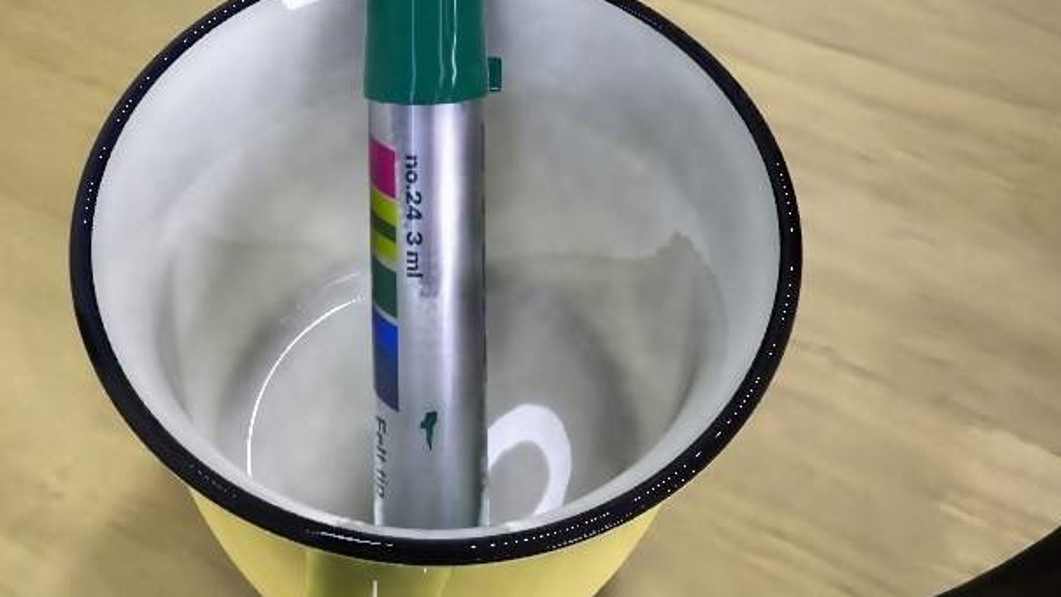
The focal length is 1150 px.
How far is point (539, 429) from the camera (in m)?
0.22
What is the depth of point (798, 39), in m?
0.28
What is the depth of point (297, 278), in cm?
22.5
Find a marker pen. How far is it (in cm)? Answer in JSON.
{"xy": [437, 179], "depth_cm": 16.5}
